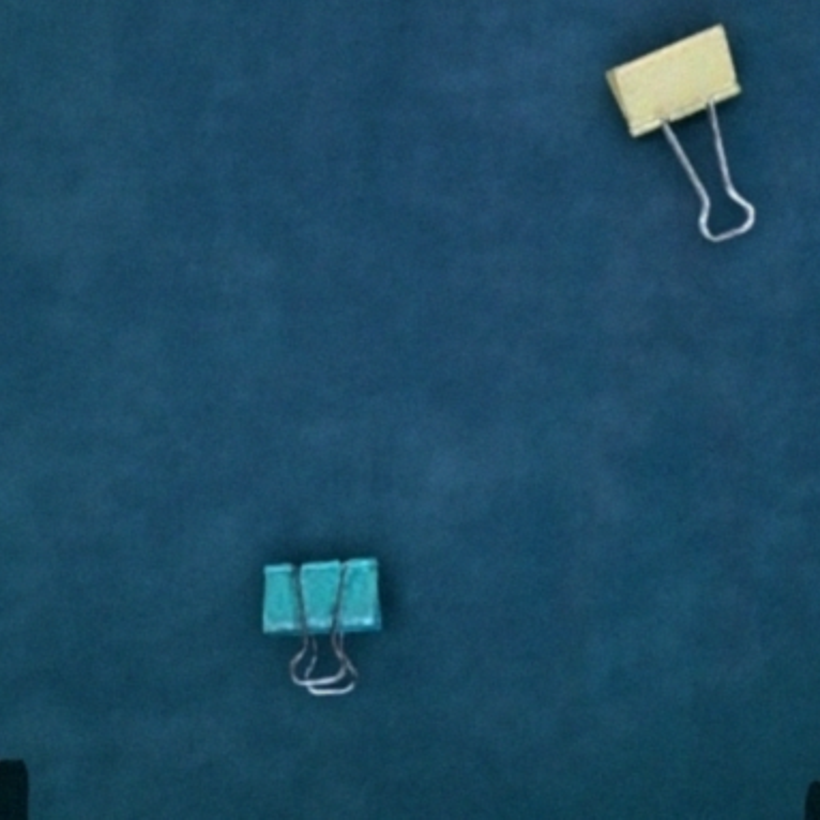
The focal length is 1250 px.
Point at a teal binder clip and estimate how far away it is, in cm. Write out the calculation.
Pixel: (311, 585)
Edge pixels: (263, 631), (380, 623)
Span in pixels = √((380 - 263)² + (631 - 623)²) = 117 px
Physical span ≈ 3.2 cm
Distance from the camera = focal length · physical span / span in pixels = 1250 · 3.2 / 117 = 34.2 cm
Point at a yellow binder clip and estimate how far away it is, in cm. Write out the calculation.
Pixel: (658, 82)
Edge pixels: (663, 49), (740, 233)
Span in pixels = √((740 - 663)² + (233 - 49)²) = 199 px
Physical span ≈ 5.6 cm
Distance from the camera = focal length · physical span / span in pixels = 1250 · 5.6 / 199 = 35.2 cm
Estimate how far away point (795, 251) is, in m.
0.355
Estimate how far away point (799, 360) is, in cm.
35.8
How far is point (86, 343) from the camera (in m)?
0.355
